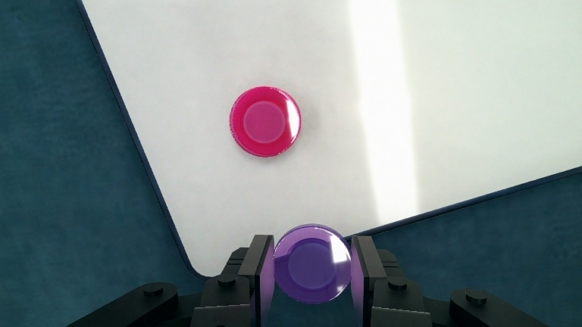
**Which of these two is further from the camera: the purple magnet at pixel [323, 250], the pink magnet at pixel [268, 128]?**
It's the pink magnet.

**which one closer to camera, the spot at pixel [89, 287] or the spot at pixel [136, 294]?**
I'd say the spot at pixel [136, 294].

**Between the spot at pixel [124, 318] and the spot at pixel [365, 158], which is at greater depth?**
It would be the spot at pixel [365, 158].

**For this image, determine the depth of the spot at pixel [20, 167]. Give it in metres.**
That's 0.208 m.

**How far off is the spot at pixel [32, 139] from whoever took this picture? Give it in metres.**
0.205 m from the camera.

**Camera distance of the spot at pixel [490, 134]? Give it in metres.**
Depth: 0.187 m.

